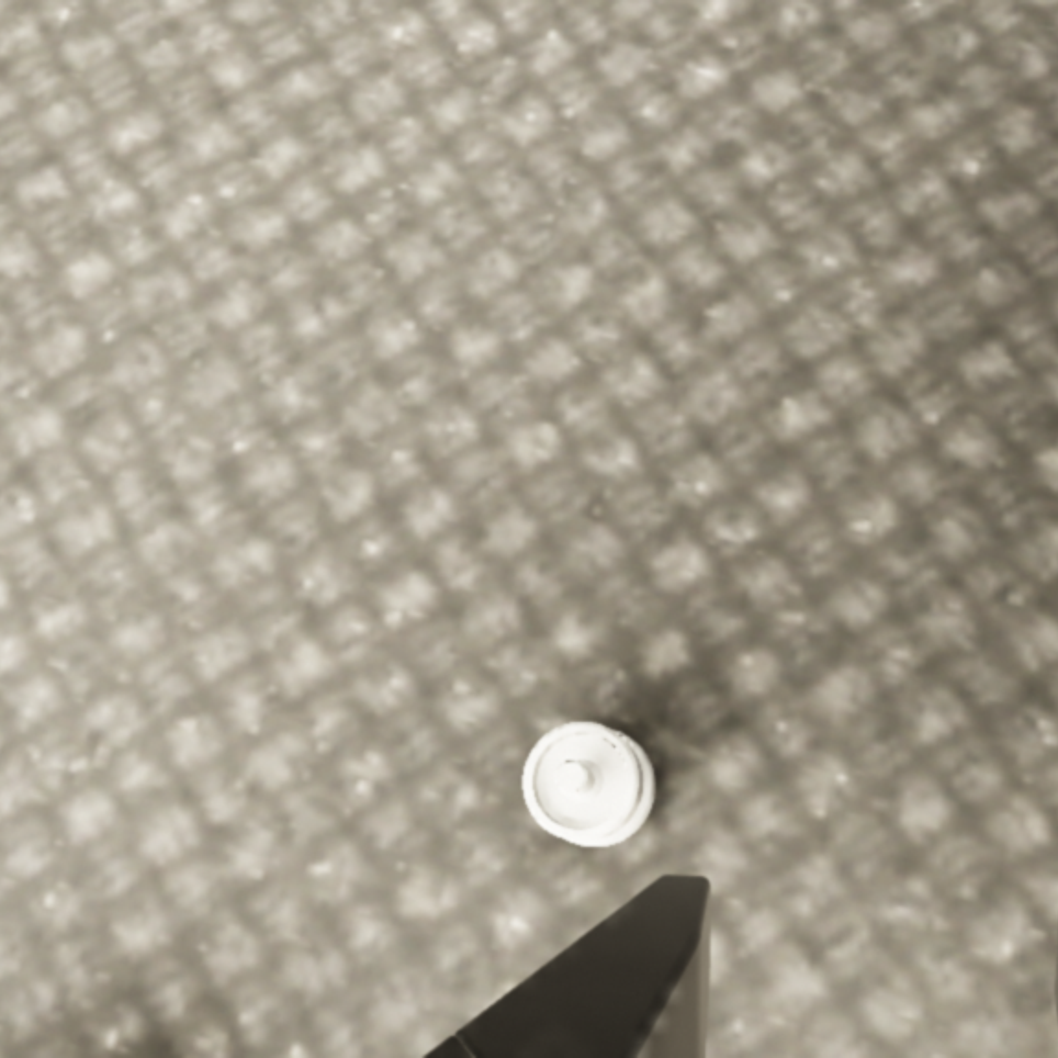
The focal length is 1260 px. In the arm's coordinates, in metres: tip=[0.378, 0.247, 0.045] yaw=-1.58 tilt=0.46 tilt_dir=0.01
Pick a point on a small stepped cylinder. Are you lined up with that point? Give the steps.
Small stepped cylinder: at (572, 763)
Going straight down, the gripper lands at: (847, 917)
Error right in the picture ≈ -0.031 m
Error up in the picture ≈ 0.016 m
Picture right, in the arm's axes = (cos(yaw), sin(yaw)) = (cos(-1.58), sin(-1.58)) = (-0.009, -1.000)
Picture up, in the arm's axes = (-sin(yaw), cos(yaw)) = (1.000, -0.009)
Move = error right × picture right + error up × picture up = -0.031 × (-0.009, -1.000) + 0.016 × (1.000, -0.009) = (0.016, 0.031) m
Target = tip + move = (0.378, 0.247) + (0.016, 0.031) = (0.394, 0.278) m
Length of the move = √(0.016² + 0.031²) = 0.035 m
Lined up (within 0.02 m)? 0.035 ≥ 0.02, so no
